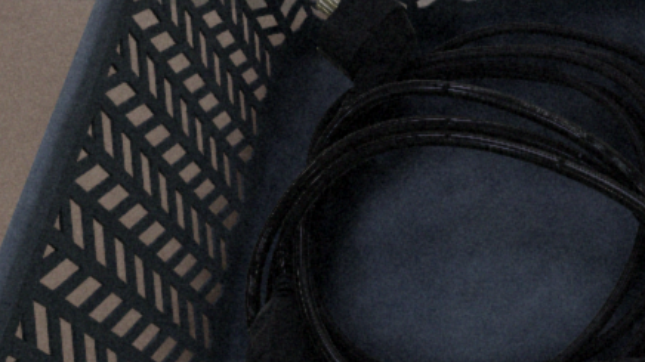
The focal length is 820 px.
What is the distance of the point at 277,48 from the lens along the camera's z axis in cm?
40.8

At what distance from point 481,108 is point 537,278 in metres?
0.087

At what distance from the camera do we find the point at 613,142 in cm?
33.7

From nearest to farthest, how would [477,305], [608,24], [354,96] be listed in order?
1. [477,305]
2. [354,96]
3. [608,24]

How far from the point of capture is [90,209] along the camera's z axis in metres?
0.267

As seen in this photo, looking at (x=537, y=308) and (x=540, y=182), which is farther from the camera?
(x=540, y=182)

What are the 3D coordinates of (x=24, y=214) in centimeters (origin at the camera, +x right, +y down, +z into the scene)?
(-8.8, 1.0, 24.1)

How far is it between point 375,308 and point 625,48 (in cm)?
14.5

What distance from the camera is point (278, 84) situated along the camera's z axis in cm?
40.8

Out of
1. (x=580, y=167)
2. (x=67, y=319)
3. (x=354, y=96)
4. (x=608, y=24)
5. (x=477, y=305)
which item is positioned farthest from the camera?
(x=608, y=24)

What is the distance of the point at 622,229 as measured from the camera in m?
0.315

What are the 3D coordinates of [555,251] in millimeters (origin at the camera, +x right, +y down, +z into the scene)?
(90, 27, 319)

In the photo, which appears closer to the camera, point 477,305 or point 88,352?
point 477,305

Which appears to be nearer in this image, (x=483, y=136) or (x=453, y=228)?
(x=483, y=136)

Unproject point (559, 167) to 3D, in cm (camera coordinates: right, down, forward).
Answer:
(8.5, -0.5, 29.6)

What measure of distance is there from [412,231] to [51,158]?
0.510ft

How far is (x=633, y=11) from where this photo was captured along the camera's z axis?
369mm

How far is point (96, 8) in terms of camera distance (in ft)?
0.928

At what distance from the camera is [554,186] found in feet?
1.098

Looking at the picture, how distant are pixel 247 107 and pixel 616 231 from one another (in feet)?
0.546

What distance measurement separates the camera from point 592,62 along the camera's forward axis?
327 mm

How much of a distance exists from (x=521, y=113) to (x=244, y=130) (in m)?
0.128

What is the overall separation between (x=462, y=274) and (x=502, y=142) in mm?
56
